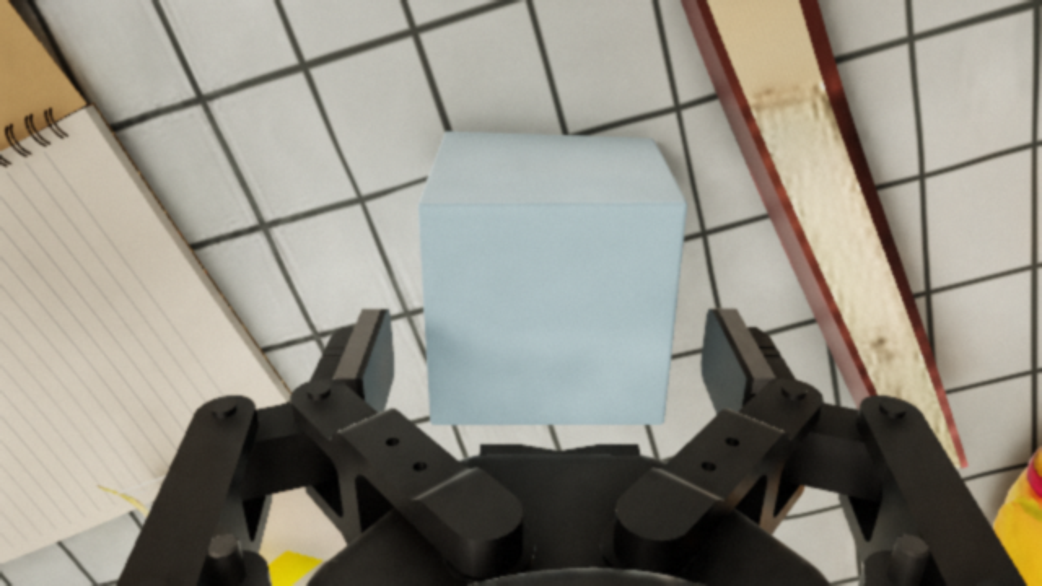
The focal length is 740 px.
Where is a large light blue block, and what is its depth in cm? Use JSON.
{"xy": [569, 292], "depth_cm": 19.9}
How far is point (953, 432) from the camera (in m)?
0.262
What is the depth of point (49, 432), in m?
0.301
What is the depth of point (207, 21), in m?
0.237
